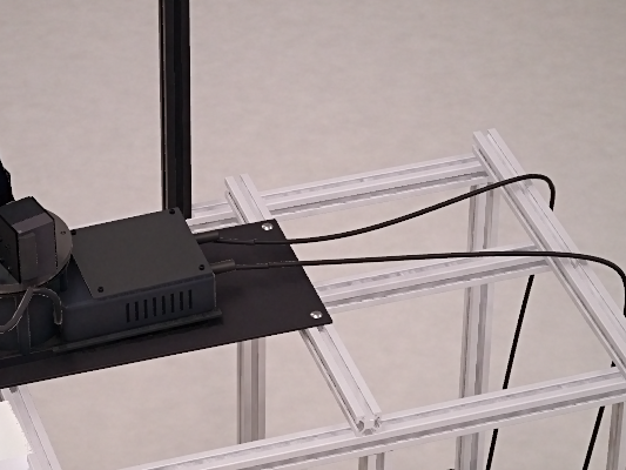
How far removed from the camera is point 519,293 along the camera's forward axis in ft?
11.543

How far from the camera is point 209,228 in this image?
97.60 inches

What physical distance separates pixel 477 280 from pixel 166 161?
0.265 m

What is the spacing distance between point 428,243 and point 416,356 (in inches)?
8.45

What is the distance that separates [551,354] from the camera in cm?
342.8

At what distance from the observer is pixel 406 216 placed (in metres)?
2.413

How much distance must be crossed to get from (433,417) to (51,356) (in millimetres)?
289

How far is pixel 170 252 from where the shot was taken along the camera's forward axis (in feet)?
7.571

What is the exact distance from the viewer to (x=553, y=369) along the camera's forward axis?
3406 mm

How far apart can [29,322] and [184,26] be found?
27.0 cm

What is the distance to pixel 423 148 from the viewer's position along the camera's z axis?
12.312 feet

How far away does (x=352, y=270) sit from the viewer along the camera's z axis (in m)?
3.548

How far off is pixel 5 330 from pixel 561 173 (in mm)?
1624

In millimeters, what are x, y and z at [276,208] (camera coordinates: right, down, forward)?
(-30, -22, 2490)

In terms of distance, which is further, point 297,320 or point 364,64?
point 364,64

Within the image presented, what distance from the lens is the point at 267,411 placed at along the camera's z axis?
3338 mm

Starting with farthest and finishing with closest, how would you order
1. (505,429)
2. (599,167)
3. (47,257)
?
1. (599,167)
2. (505,429)
3. (47,257)

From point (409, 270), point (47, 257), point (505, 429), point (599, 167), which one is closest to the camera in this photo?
point (47, 257)

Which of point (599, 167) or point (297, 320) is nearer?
point (297, 320)

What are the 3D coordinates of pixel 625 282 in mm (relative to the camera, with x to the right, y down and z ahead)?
(244, 37, 2391)

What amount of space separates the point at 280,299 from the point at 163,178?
17.1 cm

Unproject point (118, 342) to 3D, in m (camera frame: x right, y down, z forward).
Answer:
(-0.147, 0.081, 2.297)

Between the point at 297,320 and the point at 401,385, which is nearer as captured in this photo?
the point at 297,320
